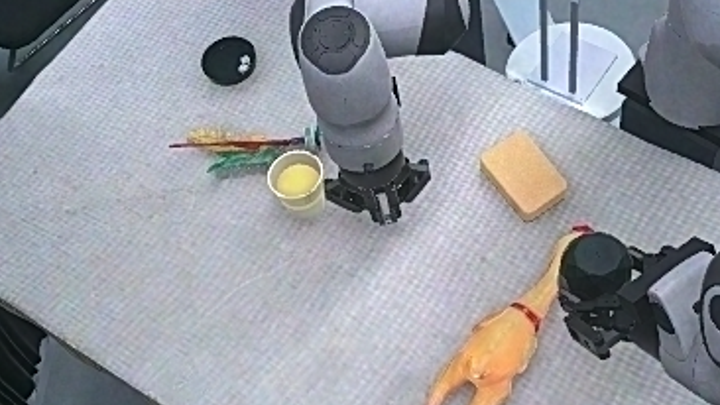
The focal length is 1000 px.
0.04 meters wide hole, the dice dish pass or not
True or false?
False.
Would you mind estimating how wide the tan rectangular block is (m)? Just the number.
0.07
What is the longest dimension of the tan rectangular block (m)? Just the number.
0.11
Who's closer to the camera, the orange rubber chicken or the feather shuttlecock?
orange rubber chicken
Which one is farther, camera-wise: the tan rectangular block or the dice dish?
dice dish
